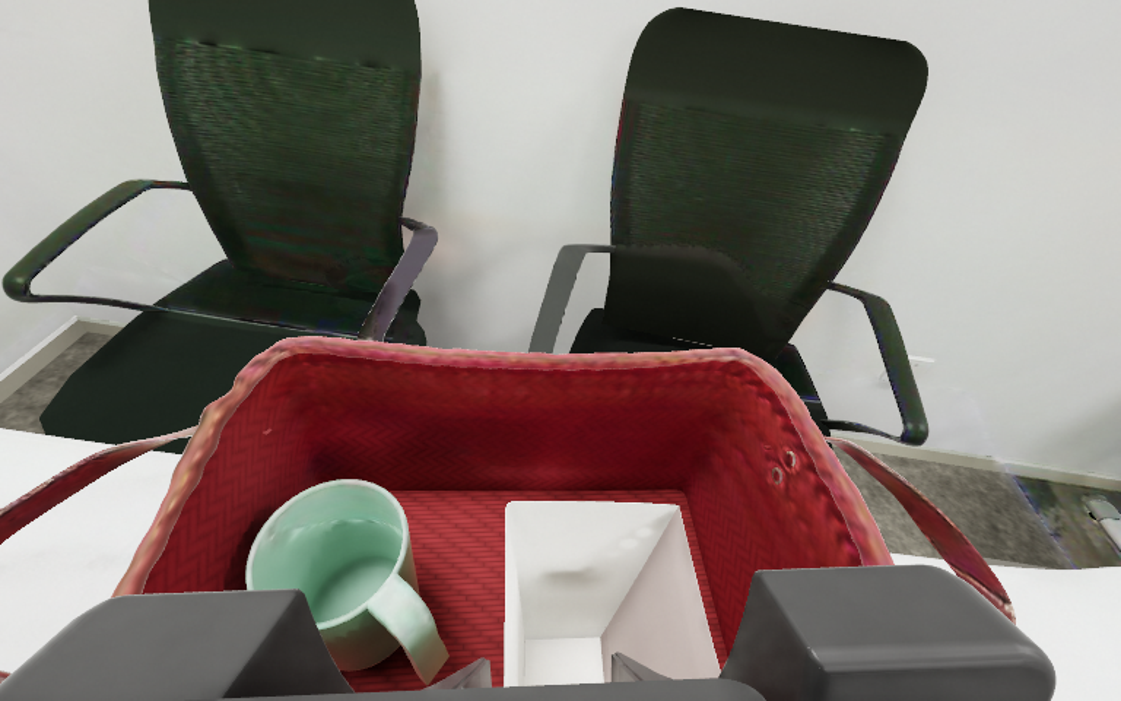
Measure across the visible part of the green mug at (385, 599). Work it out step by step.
Real span ≈ 13.7 cm
Edges: (280, 507), (449, 655)
Span in the image = √((449 − 280)² + (655 − 507)²) = 225 px
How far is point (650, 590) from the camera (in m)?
0.283
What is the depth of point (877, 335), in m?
0.801
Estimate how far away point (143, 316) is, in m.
0.955
